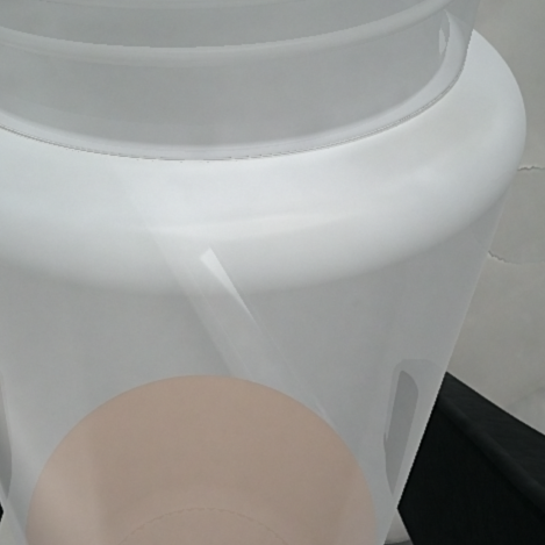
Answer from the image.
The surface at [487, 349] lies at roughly 18.5 centimetres from the camera.
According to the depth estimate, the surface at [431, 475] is 10.5 centimetres from the camera.
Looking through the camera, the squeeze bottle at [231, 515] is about 7.1 centimetres away.
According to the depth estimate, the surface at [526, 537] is 7.9 centimetres from the camera.
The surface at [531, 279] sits 18.0 centimetres from the camera.
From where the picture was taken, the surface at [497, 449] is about 9.0 centimetres away.
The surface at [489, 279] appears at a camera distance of 18.5 centimetres.
